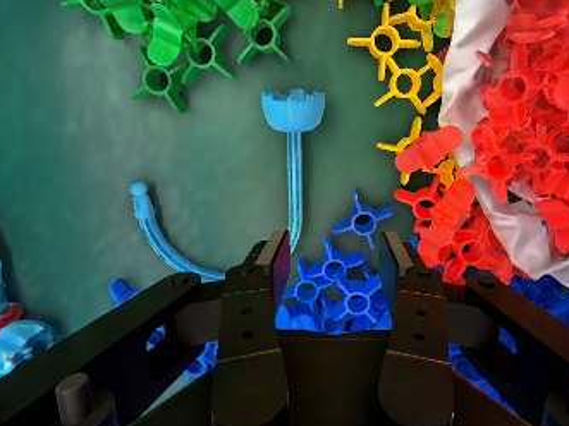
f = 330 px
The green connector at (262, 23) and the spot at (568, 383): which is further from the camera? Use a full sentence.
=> Looking at the green connector at (262, 23) and the spot at (568, 383), the one further back is the green connector at (262, 23).
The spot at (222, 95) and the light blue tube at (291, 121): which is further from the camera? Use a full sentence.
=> Looking at the spot at (222, 95) and the light blue tube at (291, 121), the one further back is the spot at (222, 95).
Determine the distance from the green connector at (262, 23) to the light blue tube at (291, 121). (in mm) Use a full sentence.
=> The segment joining the green connector at (262, 23) and the light blue tube at (291, 121) has a length of 80 millimetres.
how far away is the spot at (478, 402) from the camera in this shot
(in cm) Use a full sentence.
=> Measured from the camera, the spot at (478, 402) is 6.1 centimetres away.
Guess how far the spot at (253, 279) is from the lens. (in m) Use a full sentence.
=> Relative to the camera, the spot at (253, 279) sits at a depth of 0.110 metres.
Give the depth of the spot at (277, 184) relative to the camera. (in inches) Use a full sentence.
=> The spot at (277, 184) sits 11.6 inches from the camera.
